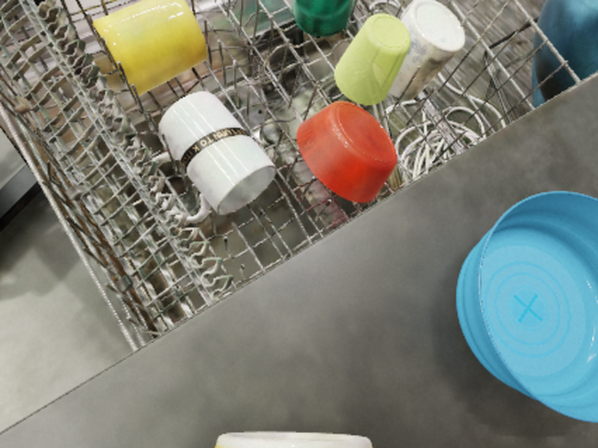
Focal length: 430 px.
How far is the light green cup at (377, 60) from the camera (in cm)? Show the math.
Real size: about 6.8 cm
Edge pixels: (348, 46), (398, 71)
Size in the image = sqrt((398 - 348)^2 + (71 - 46)^2) = 56 px
Depth = focal length * real size / size in the image = 430 * 6.8 / 56 = 52.2 cm
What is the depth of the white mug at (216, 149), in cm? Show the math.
Real size: about 13.8 cm
Edge pixels: (199, 92), (235, 210)
Size in the image = sqrt((235 - 199)^2 + (210 - 92)^2) = 123 px
Depth = focal length * real size / size in the image = 430 * 13.8 / 123 = 48.2 cm
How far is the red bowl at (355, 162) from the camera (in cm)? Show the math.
Real size: about 10.7 cm
Edge pixels: (313, 115), (383, 185)
Size in the image = sqrt((383 - 313)^2 + (185 - 115)^2) = 99 px
Depth = focal length * real size / size in the image = 430 * 10.7 / 99 = 46.5 cm
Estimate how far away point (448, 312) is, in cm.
26.2
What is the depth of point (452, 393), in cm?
24.9
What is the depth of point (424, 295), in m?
0.262
